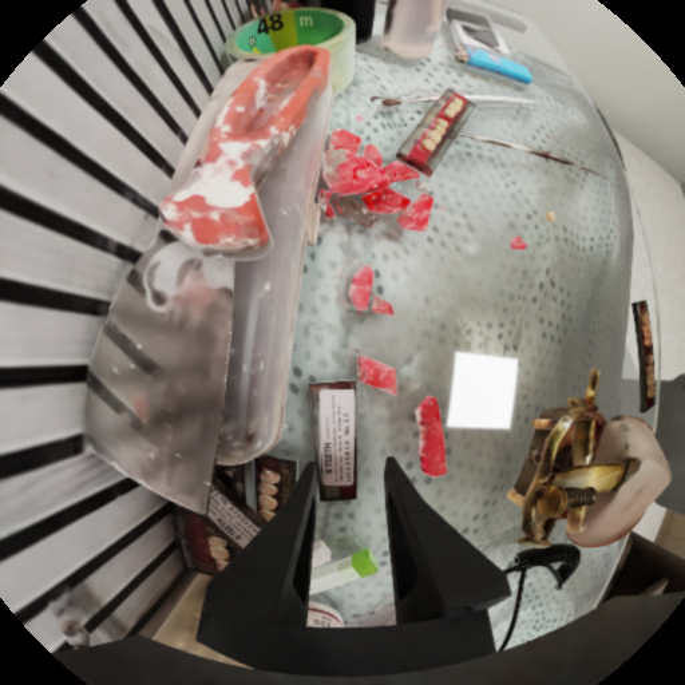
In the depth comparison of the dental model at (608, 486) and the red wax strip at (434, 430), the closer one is the dental model.
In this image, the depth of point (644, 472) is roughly 6.7 cm.
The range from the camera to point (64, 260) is 6.8 cm.
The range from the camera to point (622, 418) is 9.0 cm.
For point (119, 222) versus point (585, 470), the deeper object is point (119, 222).
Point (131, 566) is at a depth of 8.6 cm.
